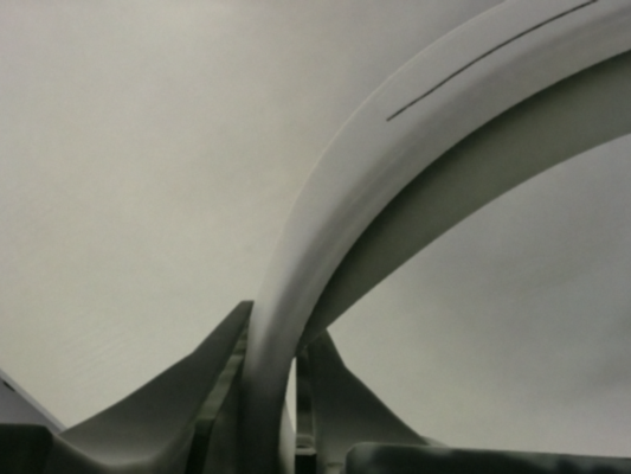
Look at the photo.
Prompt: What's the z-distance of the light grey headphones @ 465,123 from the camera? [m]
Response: 0.087 m

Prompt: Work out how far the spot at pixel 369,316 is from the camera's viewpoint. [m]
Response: 0.293 m

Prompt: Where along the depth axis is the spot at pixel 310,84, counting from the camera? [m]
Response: 0.237 m

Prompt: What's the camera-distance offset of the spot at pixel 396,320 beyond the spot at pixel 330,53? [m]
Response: 0.062 m

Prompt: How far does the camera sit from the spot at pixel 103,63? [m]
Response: 0.246 m

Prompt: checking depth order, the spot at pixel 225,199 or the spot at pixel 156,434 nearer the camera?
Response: The spot at pixel 156,434

